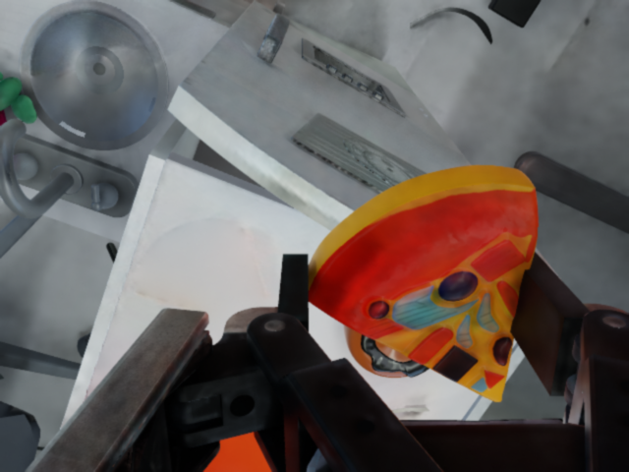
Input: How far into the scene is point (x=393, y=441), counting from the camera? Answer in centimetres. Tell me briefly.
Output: 8.4 cm from the camera.
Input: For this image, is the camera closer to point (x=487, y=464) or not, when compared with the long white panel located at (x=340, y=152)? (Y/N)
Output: Y.
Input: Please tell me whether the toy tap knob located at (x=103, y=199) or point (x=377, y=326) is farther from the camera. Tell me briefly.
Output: Farther: the toy tap knob located at (x=103, y=199)
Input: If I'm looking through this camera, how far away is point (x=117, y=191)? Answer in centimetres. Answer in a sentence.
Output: I'd say 70.2 cm.
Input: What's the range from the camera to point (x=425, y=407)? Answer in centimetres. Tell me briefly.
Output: About 38.8 cm from the camera.
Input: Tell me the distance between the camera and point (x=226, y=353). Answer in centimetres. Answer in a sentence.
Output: The camera is 12.3 cm from point (x=226, y=353).
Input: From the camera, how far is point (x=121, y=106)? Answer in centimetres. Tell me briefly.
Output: 69.5 cm, roughly.
